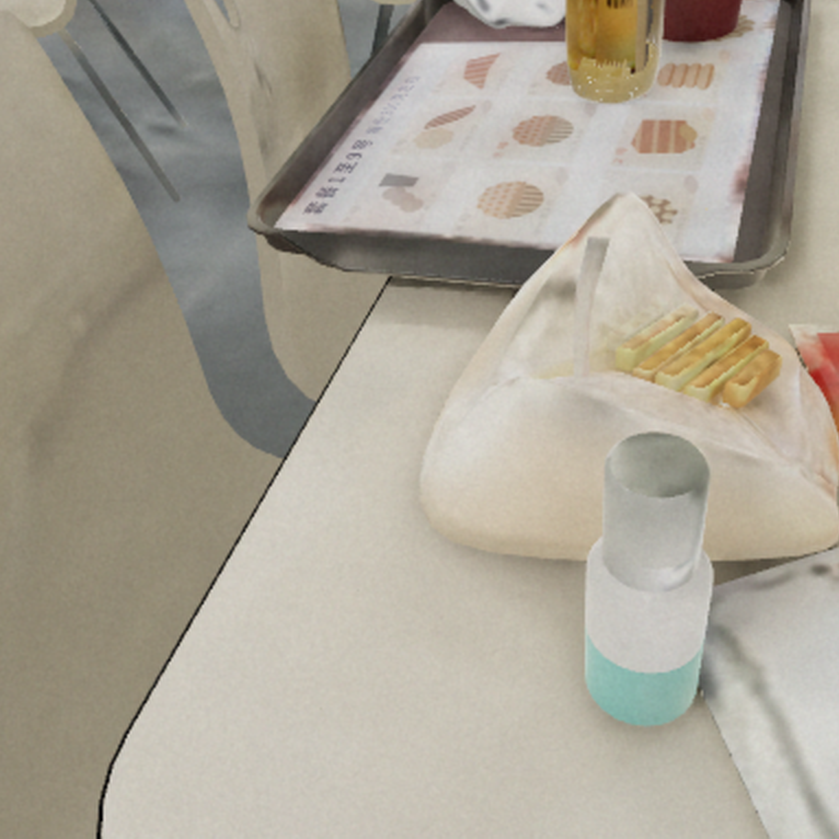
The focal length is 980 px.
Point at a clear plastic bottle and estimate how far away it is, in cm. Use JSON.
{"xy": [623, 16], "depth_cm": 59.0}
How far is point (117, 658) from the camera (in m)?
0.72
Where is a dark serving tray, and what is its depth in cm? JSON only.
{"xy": [373, 248], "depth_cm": 52.1}
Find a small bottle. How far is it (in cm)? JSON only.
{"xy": [653, 653], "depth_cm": 29.1}
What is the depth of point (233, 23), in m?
0.85
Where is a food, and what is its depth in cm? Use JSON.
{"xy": [660, 338], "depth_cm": 39.8}
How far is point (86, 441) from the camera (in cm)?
69.1
